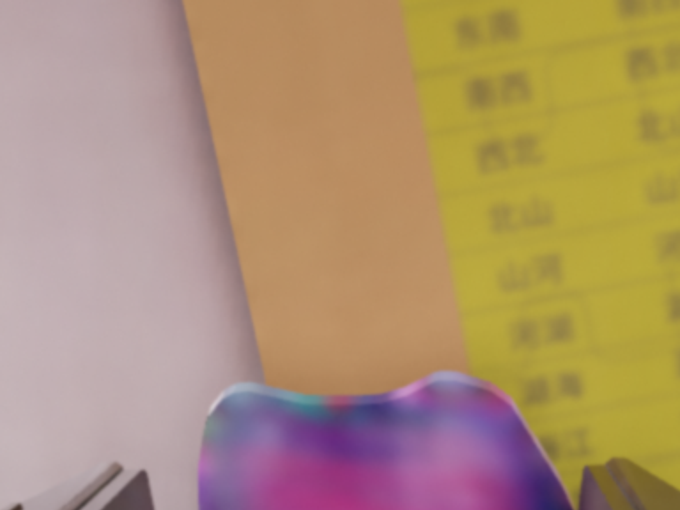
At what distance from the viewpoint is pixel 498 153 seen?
13.9cm

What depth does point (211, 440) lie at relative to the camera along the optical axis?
0.328 ft

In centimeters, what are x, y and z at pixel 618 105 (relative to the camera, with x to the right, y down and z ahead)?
(2.4, -1.3, 13.7)

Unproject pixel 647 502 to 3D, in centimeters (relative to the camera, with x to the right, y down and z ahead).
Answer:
(1.5, 1.2, 8.2)

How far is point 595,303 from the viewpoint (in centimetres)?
14.2

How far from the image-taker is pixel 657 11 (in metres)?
0.135

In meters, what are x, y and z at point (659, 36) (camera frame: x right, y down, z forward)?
(0.027, -0.018, 0.136)

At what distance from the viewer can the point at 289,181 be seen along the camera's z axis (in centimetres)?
14.0

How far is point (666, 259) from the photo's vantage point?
14.0 cm

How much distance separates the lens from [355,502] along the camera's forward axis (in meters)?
0.101

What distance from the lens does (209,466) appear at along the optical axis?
101mm

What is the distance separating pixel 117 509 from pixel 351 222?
0.182ft

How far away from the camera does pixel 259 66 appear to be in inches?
5.41

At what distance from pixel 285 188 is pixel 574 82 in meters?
0.026
